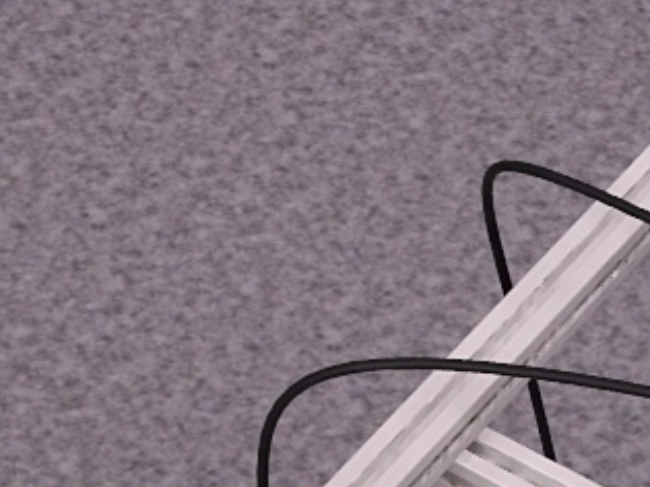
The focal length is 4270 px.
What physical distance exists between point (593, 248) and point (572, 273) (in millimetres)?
21

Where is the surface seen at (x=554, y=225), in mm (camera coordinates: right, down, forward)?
(126, -10, 2354)

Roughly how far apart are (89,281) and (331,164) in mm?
160

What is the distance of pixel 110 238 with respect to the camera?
2350mm

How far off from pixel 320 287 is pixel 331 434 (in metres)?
0.108

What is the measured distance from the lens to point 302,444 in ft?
7.353

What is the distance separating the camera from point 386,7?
8.143ft

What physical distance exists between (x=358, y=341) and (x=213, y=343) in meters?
0.078

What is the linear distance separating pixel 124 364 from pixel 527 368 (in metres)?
0.914

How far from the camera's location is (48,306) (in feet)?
7.591

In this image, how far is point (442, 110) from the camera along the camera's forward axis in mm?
2420

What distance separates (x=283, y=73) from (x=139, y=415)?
27.5 cm

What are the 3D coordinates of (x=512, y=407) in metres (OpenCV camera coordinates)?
(0.099, 0.087, 2.259)

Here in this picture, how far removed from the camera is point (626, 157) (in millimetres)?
2392

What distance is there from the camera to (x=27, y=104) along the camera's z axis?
242.7cm

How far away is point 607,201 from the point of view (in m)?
1.450

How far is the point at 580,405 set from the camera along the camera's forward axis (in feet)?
7.412

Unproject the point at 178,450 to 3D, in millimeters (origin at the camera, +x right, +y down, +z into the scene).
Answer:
(-77, 109, 2239)
